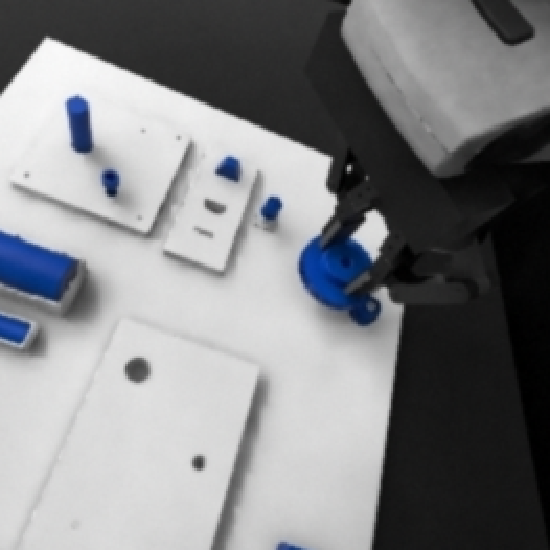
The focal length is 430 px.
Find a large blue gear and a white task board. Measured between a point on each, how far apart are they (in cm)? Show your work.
Large blue gear: at (335, 275), depth ≈ 31.3 cm
White task board: at (254, 383), depth ≈ 30.2 cm
Difference across the image ≈ 9.9 cm
Depth difference = 31.3 - 30.2 = 1.1 cm
Straight-line distance = √(difference across the image² + depth difference²) = √(9.9² + 1.1²) = 10.0 cm
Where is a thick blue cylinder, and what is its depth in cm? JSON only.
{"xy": [51, 277], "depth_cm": 27.6}
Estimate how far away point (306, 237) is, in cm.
37.7
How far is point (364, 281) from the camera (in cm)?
29.0
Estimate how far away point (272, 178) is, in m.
0.393
